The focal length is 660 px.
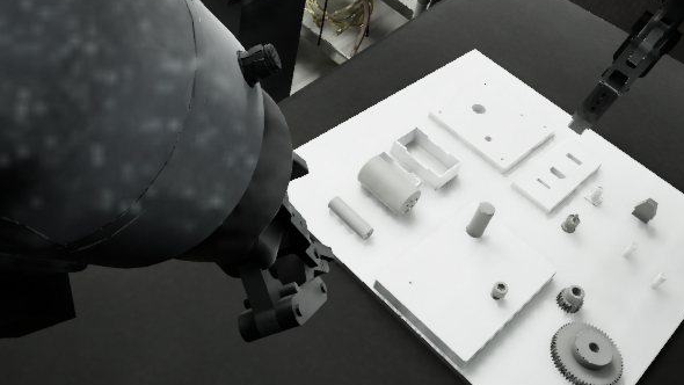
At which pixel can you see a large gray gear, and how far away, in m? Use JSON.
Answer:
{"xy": [592, 361], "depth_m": 0.566}

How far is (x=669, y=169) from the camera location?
2.614ft

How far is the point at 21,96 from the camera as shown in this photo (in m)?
0.111

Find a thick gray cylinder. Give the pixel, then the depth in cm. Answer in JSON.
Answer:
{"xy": [399, 186], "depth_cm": 64.3}

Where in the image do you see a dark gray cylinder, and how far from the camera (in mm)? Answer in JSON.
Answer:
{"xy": [481, 220], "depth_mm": 623}

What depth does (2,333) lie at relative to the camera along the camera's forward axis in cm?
22.6

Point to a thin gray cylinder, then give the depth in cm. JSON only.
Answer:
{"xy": [343, 212], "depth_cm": 63.3}

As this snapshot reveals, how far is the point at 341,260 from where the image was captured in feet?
2.004

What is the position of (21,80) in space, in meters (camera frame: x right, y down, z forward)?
(-0.053, -0.019, 0.110)

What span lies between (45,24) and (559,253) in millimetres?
623

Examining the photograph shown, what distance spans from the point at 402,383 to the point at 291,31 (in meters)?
0.609

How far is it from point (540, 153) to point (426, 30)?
0.806ft

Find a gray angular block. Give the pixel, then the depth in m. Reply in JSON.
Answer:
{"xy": [649, 212], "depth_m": 0.707}

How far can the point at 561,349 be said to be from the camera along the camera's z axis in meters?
0.581

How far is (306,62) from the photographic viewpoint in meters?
2.071

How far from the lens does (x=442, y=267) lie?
2.002 feet

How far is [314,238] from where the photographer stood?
0.626 metres

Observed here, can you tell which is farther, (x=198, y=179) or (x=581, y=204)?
(x=581, y=204)

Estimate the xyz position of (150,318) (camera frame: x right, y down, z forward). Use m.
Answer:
(-0.158, 0.103, 0.544)

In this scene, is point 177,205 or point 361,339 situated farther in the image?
point 361,339

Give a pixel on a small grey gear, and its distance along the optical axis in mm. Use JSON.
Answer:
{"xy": [572, 296], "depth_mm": 609}

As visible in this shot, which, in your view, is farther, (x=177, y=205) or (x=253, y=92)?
(x=253, y=92)

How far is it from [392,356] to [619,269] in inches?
10.41
